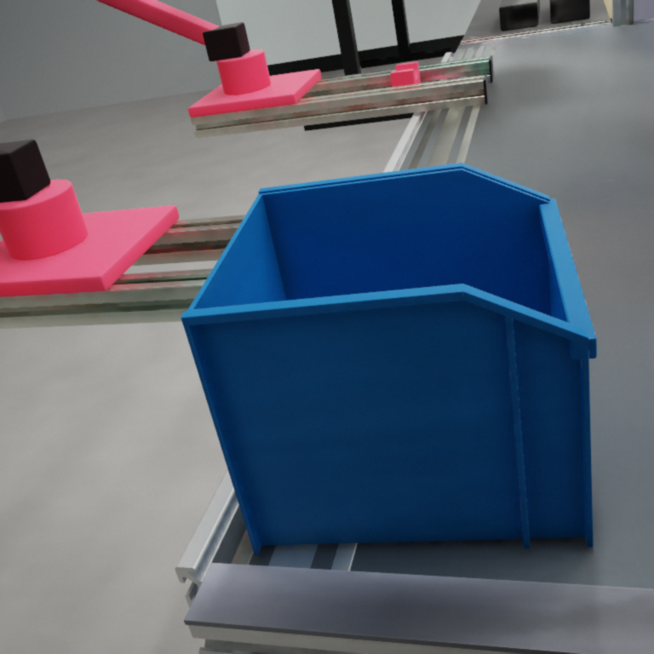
Q1. What's the depth to the blue parts bin at (x=426, y=322)? Tell me briefly.
A1. Looks like 294 millimetres.

Q2. From where the camera stands, is the spot at pixel (x=220, y=248) or the spot at pixel (x=519, y=356) closer? Tell me briefly.
A2. The spot at pixel (x=519, y=356) is in front.

Q3. Which is nearest the camera out of the spot at pixel (x=476, y=14) and the spot at pixel (x=387, y=476)? Tell me briefly.
A3. The spot at pixel (x=387, y=476) sits closer.

Q4. What depth does the camera see the spot at pixel (x=167, y=258) at? Tell me briefly.
A4. Estimated at 695 millimetres.

Q5. Could you tell me how far apart the spot at pixel (x=167, y=258) and the blue parts bin at (x=426, y=322) really are? Tell me briefly.
A5. Best guess: 444 millimetres.

Q6. what is distance of the spot at pixel (x=605, y=419) to the camera
Tell me briefly.
A6. That's 403 millimetres.

Q7. Taking 120 millimetres as the threshold, is the spot at pixel (x=480, y=355) beyond it from the camera? Return a boolean.
A7. True

